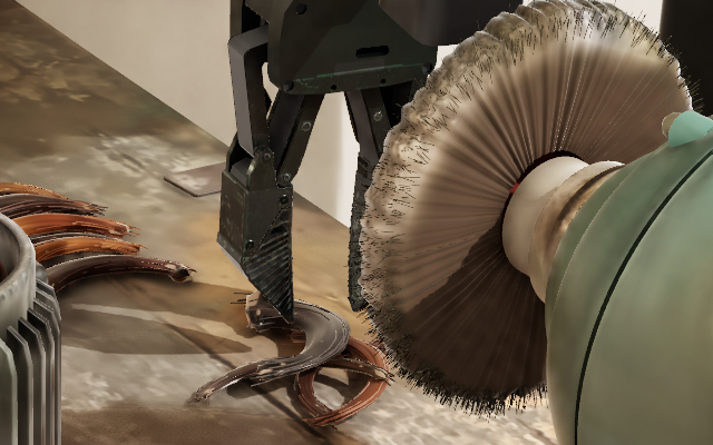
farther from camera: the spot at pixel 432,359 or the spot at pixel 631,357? The spot at pixel 432,359, by depth.
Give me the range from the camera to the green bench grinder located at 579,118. Roughly 84.3 cm from the viewpoint.
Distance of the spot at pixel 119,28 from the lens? Looks like 171.1 cm.
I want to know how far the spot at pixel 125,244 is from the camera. The spot at pixel 125,244 sits about 114.9 cm away.
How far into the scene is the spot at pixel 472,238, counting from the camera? 83.0 cm or so.
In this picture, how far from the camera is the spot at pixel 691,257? Around 69.0 cm.
